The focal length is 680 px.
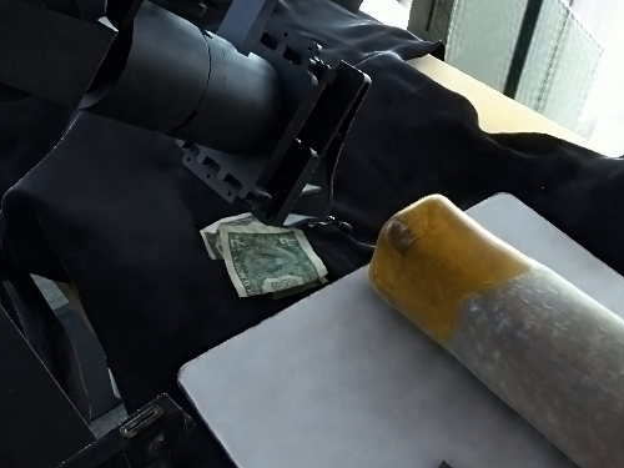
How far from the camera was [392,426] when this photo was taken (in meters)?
0.382

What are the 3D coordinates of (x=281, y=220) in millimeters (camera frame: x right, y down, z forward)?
(-17, -8, 386)

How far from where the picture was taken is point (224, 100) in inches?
13.00

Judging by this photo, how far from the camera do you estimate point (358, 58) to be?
683 mm

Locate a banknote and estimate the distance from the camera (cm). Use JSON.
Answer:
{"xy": [280, 268], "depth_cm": 47.0}

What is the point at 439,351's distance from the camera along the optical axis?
0.420 m

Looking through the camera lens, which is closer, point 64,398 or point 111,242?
point 64,398

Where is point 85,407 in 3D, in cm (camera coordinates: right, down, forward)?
(-20.5, 15.7, 62.7)

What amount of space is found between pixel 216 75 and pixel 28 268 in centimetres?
23.0

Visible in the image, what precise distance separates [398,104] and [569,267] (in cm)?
20.6

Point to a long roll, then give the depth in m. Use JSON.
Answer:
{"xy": [558, 343], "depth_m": 0.356}

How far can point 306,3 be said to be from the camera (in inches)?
29.93

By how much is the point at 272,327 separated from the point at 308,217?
0.074 m

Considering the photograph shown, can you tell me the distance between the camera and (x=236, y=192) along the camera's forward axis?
15.07 inches

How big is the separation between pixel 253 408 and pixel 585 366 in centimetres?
17.9

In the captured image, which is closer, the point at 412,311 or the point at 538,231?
the point at 412,311

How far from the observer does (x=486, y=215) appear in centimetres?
51.3

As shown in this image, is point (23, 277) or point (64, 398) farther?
point (23, 277)

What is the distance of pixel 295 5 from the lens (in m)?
0.750
